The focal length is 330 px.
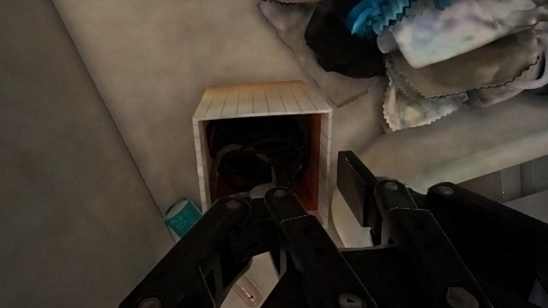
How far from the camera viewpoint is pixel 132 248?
0.640 ft

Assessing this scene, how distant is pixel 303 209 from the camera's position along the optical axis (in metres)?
0.12

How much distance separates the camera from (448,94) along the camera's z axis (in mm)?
196

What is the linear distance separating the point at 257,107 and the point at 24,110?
0.11m

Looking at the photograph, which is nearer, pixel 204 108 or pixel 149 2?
pixel 204 108

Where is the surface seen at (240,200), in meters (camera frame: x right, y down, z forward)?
(-0.013, 0.017, 0.123)

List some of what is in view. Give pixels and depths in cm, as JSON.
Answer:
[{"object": "square container", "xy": [269, 92], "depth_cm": 18.7}]

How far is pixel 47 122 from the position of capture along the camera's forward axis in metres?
0.15

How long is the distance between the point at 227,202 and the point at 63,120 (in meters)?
0.11

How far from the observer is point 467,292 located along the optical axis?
3.07 inches

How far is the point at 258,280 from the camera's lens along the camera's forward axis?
0.931ft

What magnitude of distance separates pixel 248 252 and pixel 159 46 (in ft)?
0.49

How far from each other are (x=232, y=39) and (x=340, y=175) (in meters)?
0.11

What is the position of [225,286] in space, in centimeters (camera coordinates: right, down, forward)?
(-1.7, 4.6, 11.4)

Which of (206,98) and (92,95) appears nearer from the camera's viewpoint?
(206,98)

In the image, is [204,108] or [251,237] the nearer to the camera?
[251,237]

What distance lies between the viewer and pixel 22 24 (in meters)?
0.16

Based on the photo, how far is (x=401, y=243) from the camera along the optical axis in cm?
9.8
